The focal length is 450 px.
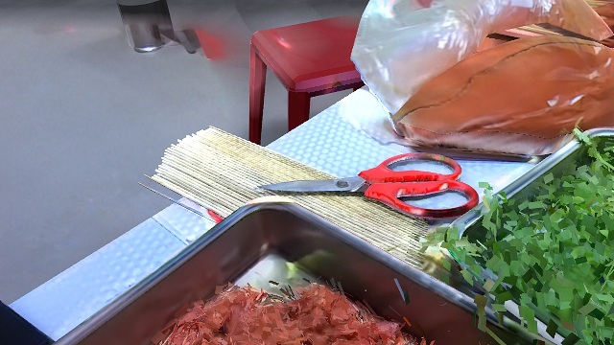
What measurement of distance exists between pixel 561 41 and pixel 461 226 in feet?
0.979

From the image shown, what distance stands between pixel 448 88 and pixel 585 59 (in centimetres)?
14.6

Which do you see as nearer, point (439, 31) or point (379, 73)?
point (439, 31)

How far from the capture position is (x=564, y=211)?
0.373 meters

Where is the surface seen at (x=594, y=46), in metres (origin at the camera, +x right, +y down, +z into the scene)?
(0.319, -0.140, 0.502)

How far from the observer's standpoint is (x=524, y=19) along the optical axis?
477mm

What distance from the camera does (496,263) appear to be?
289 millimetres

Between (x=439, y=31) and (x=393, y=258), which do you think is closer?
(x=393, y=258)

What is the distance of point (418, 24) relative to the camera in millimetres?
492

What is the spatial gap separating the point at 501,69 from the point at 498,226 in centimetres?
22.9

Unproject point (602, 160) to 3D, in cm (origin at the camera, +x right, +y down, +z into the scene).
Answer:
(28.2, -1.1, 43.0)

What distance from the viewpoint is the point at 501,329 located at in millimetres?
282

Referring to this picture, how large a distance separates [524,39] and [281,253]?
378mm

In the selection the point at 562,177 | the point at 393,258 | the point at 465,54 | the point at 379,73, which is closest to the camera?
the point at 393,258

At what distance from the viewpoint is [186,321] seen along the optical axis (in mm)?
336

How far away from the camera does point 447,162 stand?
1.596 feet

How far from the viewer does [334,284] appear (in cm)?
35.5
